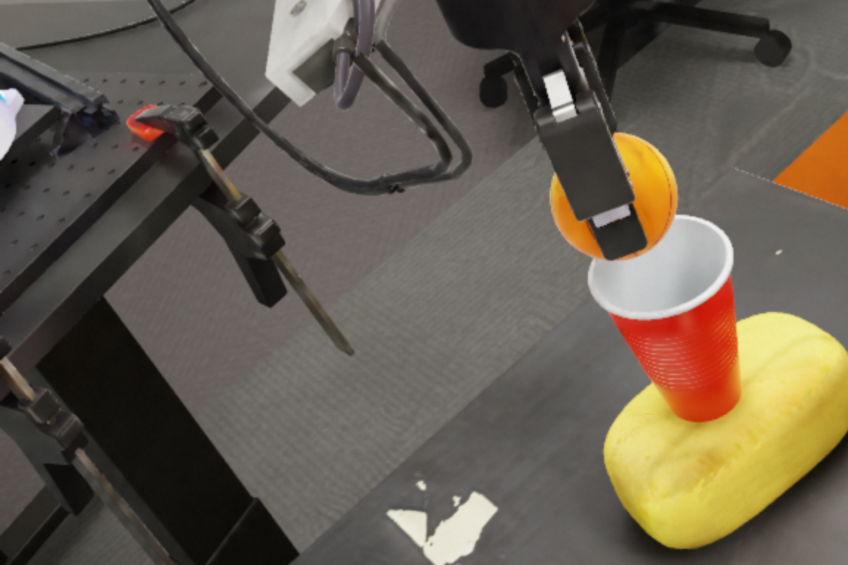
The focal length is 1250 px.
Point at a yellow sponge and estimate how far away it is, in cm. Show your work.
Position in the image: (660, 470)
Edge pixels: (624, 506), (844, 349)
Apparent size = √((844 − 624)² + (506 − 349)²) = 270 px
Real size ≈ 15.0 cm
Distance from the camera = focal length × real size / apparent size = 1250 × 15.0 / 270 = 69.4 cm
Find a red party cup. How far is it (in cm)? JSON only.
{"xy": [691, 350], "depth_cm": 63.4}
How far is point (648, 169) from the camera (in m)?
0.591
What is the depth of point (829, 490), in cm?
68.2
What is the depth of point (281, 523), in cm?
186.5
